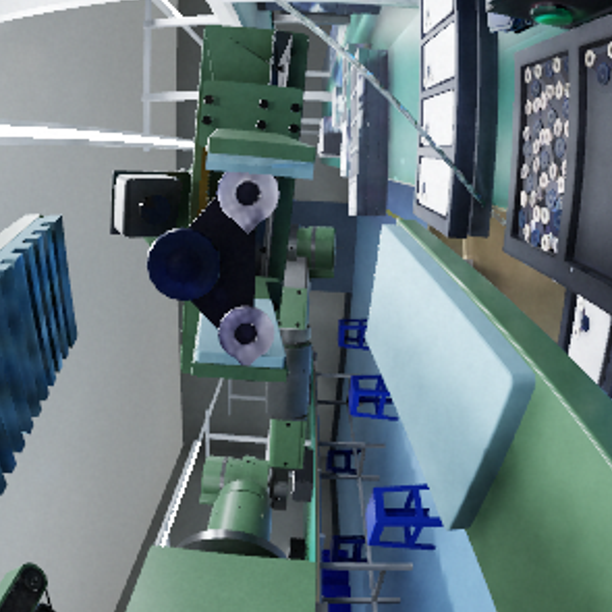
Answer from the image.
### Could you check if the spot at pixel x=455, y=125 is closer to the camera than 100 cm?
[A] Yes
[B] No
A

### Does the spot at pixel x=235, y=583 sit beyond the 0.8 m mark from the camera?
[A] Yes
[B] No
B

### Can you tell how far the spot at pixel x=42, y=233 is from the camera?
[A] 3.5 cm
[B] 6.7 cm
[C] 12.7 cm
B

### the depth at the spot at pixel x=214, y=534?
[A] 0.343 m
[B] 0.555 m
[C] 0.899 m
B

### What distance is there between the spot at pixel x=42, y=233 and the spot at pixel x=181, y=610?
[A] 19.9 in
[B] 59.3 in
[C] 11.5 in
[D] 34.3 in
A

